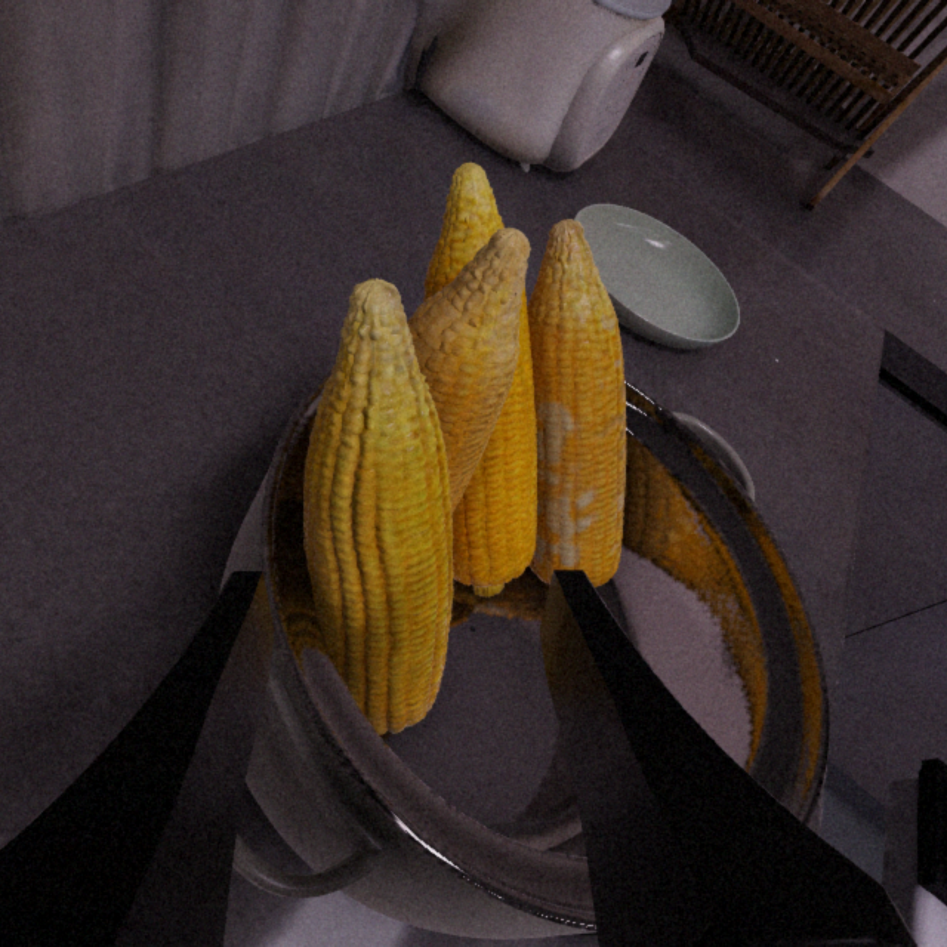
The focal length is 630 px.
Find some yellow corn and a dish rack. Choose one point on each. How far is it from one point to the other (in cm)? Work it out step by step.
Yellow corn: pixel (400, 595), depth ≈ 20.4 cm
Dish rack: pixel (706, 40), depth ≈ 109.1 cm
Difference in the image plane ≈ 95.7 cm
Depth difference = 109.1 - 20.4 = 88.7 cm
Total distance = sqrt(difference in the image plane^2 + depth difference^2) = sqrt(95.7^2 + 88.7^2) = 130.5 cm
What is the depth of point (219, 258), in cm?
46.9
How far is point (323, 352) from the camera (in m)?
0.453
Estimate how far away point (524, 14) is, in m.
0.585
